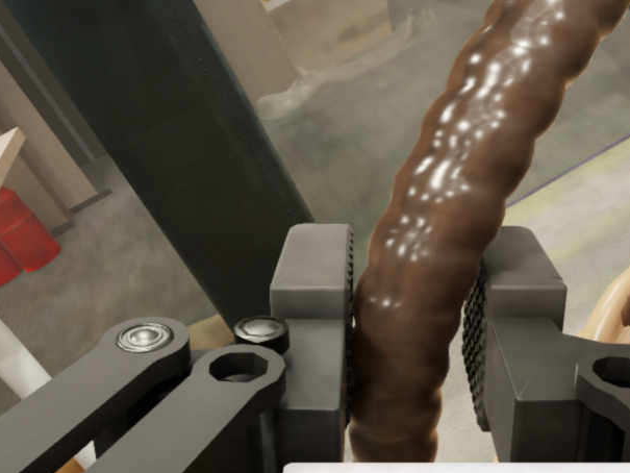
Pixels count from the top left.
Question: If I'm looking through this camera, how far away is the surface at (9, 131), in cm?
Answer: approximately 143 centimeters

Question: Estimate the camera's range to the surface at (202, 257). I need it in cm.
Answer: approximately 161 centimeters

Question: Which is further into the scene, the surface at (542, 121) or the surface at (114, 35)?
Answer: the surface at (114, 35)

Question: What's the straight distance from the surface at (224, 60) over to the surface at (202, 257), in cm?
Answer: approximately 42 centimeters

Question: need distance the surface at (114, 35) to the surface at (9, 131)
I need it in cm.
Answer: approximately 26 centimeters

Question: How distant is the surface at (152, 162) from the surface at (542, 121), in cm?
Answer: approximately 149 centimeters

